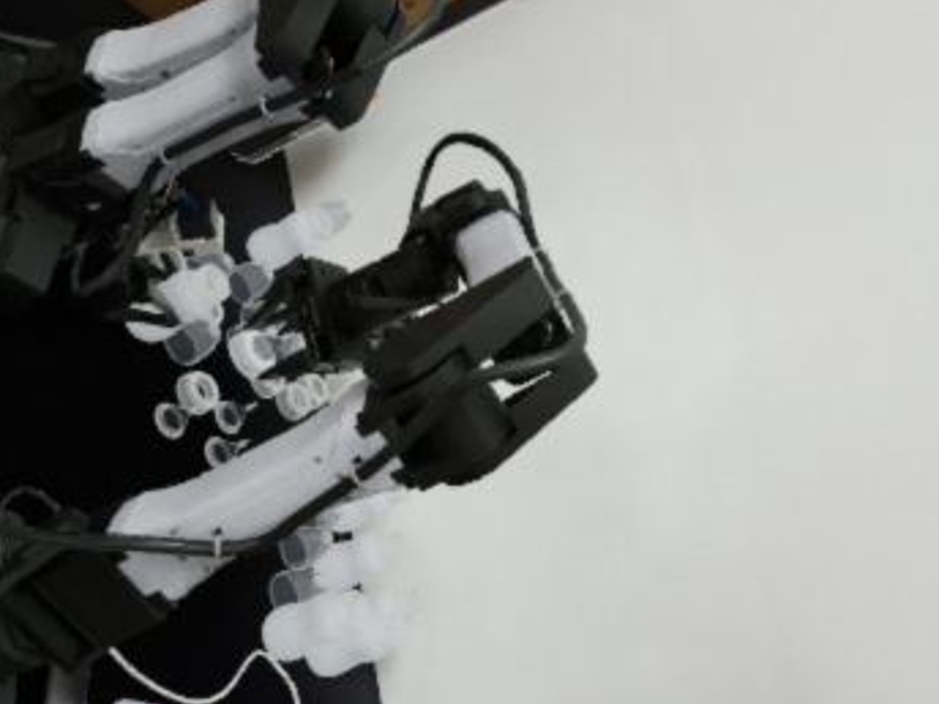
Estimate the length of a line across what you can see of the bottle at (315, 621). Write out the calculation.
Real size ≈ 10.2 cm
Edges: (264, 642), (365, 602)
Size in pixels = √((365 - 264)² + (642 - 602)²) = 109 px
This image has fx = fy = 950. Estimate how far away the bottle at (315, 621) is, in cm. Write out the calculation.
Depth = focal length × real size / size in pixels = 950 × 10.2 / 109 = 88.9 cm
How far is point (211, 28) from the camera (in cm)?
72.6
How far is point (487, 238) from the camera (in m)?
0.740
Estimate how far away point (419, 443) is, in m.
0.582
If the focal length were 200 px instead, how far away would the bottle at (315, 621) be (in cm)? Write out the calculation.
Depth = focal length × real size / size in pixels = 200 × 10.2 / 109 = 18.7 cm
